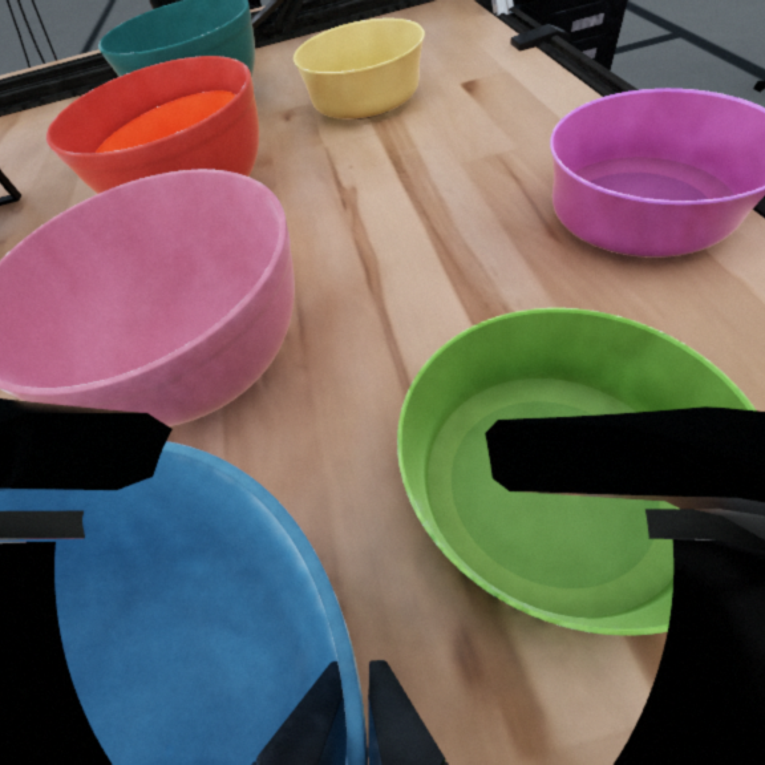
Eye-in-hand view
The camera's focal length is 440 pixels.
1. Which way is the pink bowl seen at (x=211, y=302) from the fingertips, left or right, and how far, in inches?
Left by 3.8 in
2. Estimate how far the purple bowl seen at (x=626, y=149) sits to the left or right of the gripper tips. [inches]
Right by 6.8 in
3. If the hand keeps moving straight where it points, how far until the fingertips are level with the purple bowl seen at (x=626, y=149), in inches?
~8.0 in
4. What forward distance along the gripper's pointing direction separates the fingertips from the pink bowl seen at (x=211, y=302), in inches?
~6.9 in
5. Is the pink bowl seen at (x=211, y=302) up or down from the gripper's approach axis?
Up
